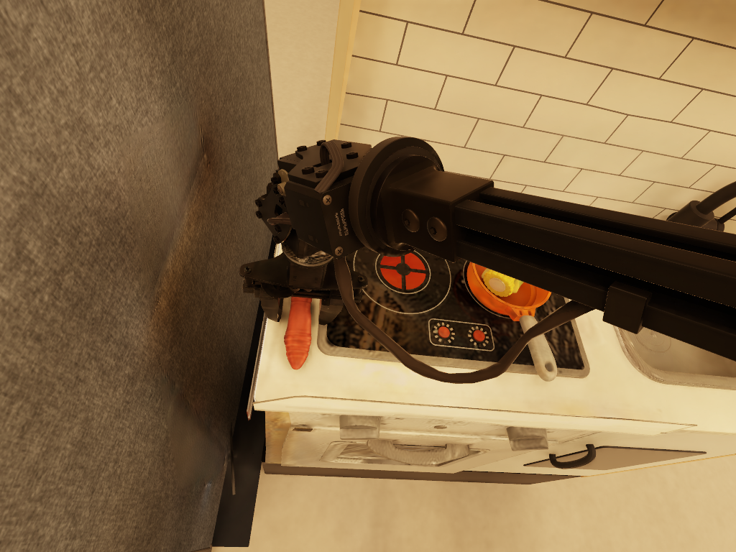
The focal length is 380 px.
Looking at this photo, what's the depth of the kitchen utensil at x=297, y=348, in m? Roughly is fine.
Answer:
That's 0.33 meters.
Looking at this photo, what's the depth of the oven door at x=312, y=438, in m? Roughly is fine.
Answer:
That's 0.47 meters.
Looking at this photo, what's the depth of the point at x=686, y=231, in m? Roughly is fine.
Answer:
That's 0.09 meters.
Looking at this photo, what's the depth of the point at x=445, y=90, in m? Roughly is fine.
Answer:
That's 0.38 meters.
